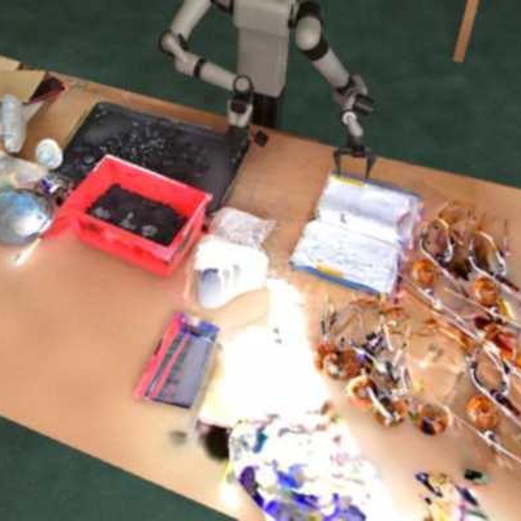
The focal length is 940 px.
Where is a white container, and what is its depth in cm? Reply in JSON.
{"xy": [237, 275], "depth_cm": 290.2}
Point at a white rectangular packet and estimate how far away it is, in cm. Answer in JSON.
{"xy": [334, 252], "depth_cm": 304.1}
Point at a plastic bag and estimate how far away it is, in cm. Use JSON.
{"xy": [305, 476], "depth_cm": 249.0}
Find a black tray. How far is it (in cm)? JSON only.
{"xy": [215, 186], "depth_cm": 321.7}
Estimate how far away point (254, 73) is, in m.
3.406
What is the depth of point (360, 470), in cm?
251.8
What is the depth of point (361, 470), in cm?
251.9
